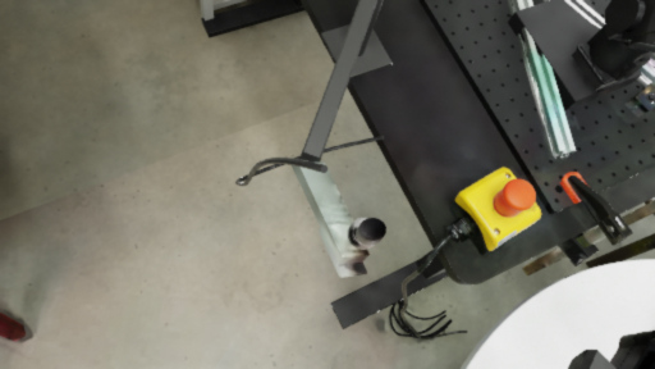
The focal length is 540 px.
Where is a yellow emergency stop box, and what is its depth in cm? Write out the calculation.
Position in the image: (471, 221)
Edges: (470, 185), (506, 240)
Apparent size = sqrt((506 - 470)^2 + (240 - 185)^2) = 66 px
Real size: about 7.7 cm
Distance from the camera = focal length * real size / apparent size = 540 * 7.7 / 66 = 63.0 cm
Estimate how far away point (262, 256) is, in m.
1.479
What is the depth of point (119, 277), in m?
1.398
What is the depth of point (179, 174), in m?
1.523
